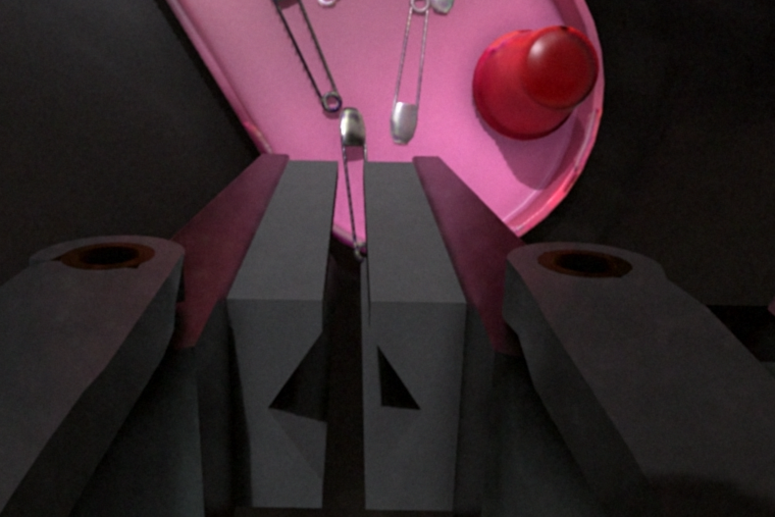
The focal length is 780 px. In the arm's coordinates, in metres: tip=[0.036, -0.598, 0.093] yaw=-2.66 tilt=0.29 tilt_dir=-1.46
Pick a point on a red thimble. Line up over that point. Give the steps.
Red thimble: pixel (529, 70)
Going straight down, the gripper lands at: (337, 226)
Error right in the image: about 0.030 m
Error up in the image: about 0.026 m
Image right, in the arm's axes = (cos(yaw), sin(yaw)) = (cos(-2.66), sin(-2.66)) = (-0.886, -0.463)
Image up, in the arm's axes = (-sin(yaw), cos(yaw)) = (0.463, -0.886)
Move = error right * image right + error up * image up = 0.030 * (-0.886, -0.463) + 0.026 * (0.463, -0.886) = (-0.015, -0.037) m
Target = tip + move = (0.036, -0.598) + (-0.015, -0.037) = (0.021, -0.635) m
Length of the move = sqrt((-0.015)^2 + (-0.037)^2) = 0.040 m
Lined up already (within 0.02 m)? 0.040 >= 0.02, so no
